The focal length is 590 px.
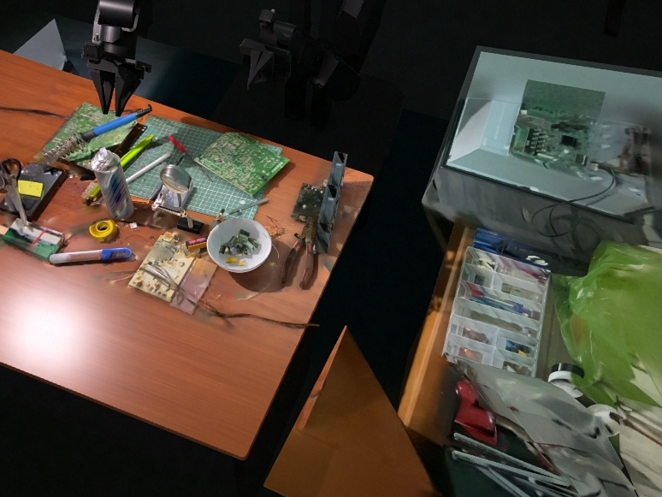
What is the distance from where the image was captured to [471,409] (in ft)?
3.53

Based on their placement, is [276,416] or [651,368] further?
[276,416]

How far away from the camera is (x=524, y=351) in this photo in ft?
3.90

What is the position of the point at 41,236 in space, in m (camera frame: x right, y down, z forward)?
(-0.516, -0.021, 1.066)

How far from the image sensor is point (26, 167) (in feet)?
3.79

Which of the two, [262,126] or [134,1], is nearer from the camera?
[134,1]

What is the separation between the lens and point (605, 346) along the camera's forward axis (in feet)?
3.50

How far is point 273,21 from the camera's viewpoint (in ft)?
3.77

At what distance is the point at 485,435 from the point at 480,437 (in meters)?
0.01

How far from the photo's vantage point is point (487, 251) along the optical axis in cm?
131.4

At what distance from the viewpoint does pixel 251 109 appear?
2048mm

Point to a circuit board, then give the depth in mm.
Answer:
[224, 156], 1216 mm

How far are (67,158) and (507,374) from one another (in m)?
0.94

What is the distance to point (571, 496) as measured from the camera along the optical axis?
3.399 ft

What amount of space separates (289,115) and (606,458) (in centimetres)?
143.6

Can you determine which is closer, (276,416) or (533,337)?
(533,337)

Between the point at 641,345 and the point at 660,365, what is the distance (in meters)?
0.05

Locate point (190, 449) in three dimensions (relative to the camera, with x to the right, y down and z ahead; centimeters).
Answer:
(-25.6, 36.6, 108.0)
